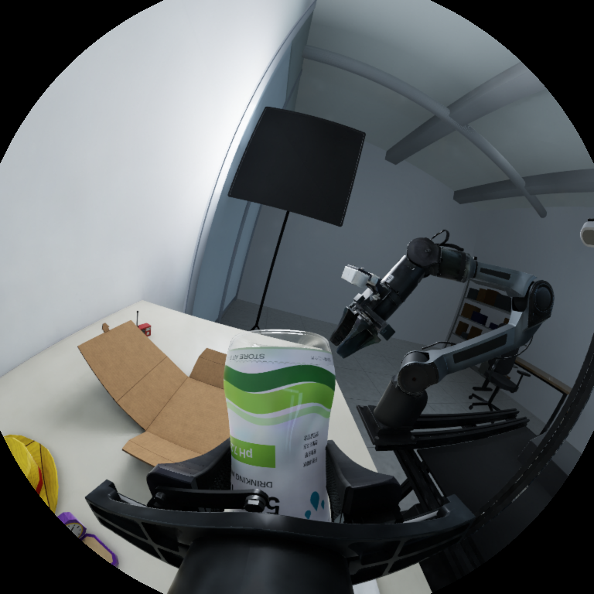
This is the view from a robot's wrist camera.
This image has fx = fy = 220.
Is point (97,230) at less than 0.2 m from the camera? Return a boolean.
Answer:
false
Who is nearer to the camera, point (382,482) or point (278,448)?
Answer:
point (382,482)
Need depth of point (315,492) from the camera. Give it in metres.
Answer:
0.093
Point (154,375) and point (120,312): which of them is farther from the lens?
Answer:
point (120,312)
